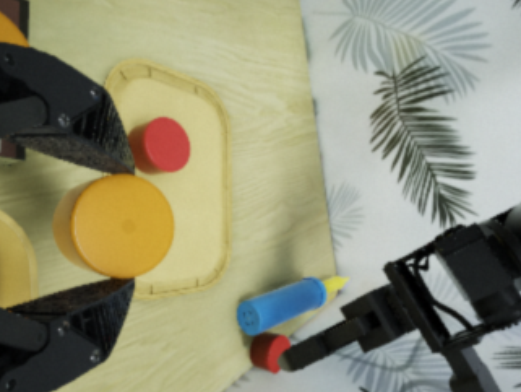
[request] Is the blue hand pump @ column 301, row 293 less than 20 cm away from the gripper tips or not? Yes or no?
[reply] no
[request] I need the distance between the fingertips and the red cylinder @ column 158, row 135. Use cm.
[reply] 17.8
